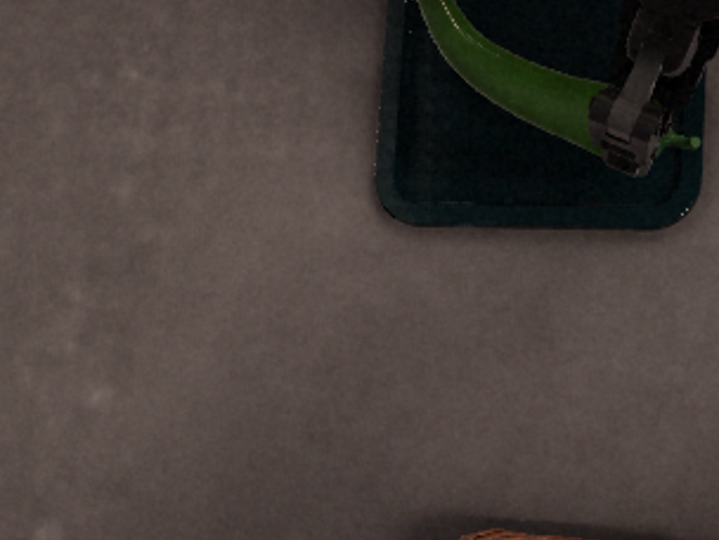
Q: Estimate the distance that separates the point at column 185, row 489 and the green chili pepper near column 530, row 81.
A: Roughly 27.4 cm in a straight line.
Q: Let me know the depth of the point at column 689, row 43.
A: 40.1 cm.
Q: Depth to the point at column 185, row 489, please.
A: I'd say 58.5 cm.
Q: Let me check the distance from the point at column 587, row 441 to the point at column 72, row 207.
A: Close to 31.4 cm.
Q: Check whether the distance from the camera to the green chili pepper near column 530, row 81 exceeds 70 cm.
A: No.
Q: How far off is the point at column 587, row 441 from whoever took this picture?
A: The depth is 54.0 cm.
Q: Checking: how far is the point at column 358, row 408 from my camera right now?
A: Around 57.1 cm.
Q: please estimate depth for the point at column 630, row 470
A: Somewhere near 53.2 cm.
